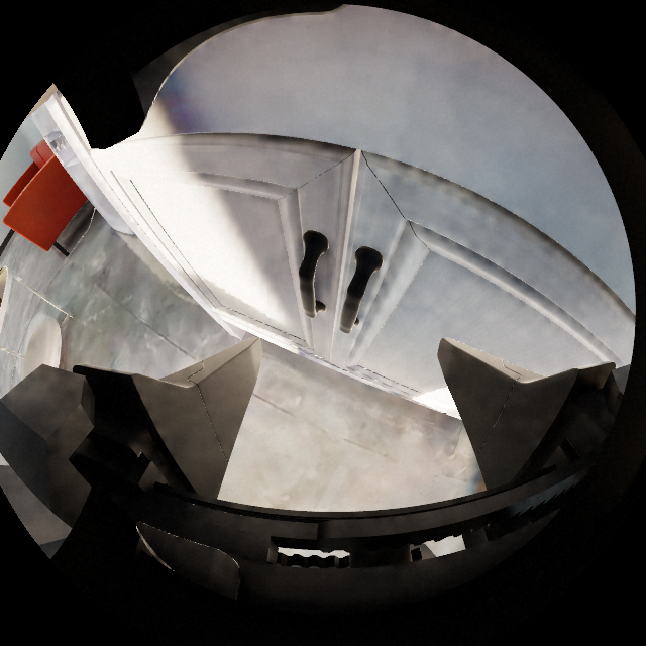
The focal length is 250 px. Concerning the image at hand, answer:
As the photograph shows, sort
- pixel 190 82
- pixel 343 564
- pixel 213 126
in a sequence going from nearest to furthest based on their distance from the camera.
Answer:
pixel 343 564 → pixel 190 82 → pixel 213 126

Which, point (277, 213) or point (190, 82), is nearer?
point (190, 82)

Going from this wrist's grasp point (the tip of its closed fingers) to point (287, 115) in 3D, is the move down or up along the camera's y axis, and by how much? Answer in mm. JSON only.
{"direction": "up", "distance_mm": 106}

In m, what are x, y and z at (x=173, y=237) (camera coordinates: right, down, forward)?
(-0.200, -0.114, 0.277)

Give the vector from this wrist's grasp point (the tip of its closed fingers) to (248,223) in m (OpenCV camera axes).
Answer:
(-0.076, -0.096, 0.079)

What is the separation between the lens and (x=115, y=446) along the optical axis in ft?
0.13

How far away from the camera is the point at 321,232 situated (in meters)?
0.16

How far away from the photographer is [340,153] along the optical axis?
0.10 m

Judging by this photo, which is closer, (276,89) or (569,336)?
(276,89)

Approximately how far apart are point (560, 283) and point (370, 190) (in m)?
0.11

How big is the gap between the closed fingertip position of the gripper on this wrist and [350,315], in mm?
79

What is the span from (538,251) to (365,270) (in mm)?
104

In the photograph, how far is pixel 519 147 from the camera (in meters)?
0.05

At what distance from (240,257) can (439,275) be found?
0.20 m

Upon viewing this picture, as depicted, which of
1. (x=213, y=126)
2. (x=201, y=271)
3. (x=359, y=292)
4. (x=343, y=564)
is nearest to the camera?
(x=343, y=564)

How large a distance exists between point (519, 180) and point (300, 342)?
430 millimetres

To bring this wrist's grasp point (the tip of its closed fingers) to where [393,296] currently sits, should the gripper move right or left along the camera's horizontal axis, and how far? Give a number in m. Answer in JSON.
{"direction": "right", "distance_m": 0.041}

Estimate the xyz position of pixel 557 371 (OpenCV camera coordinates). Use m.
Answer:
(0.222, 0.046, 0.158)

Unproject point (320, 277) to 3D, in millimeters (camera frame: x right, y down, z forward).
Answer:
(-2, -39, 211)

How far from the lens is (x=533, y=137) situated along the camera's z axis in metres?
0.05

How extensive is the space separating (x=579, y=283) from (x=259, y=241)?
0.24 meters

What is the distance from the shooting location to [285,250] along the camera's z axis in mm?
211

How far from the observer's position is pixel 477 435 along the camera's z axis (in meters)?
0.07

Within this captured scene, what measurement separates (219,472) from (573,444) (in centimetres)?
10.9

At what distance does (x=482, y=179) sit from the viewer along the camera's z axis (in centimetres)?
7.5

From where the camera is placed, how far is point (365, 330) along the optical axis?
267mm

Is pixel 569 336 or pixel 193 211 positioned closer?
pixel 569 336
